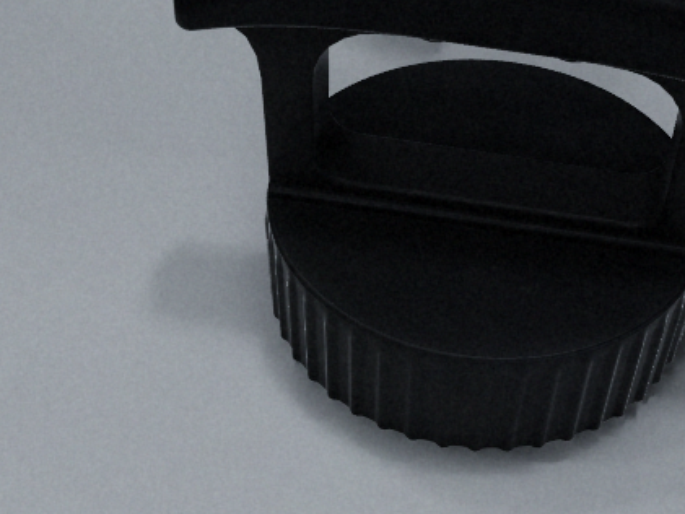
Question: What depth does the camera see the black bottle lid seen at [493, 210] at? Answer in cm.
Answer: 20.7cm

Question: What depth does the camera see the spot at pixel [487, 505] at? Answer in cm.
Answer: 19.9cm

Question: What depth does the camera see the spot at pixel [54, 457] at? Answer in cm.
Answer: 20.5cm

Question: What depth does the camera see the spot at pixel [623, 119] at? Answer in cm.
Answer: 22.6cm

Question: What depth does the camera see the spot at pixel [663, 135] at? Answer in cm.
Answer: 22.3cm

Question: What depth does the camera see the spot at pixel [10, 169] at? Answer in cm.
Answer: 24.8cm

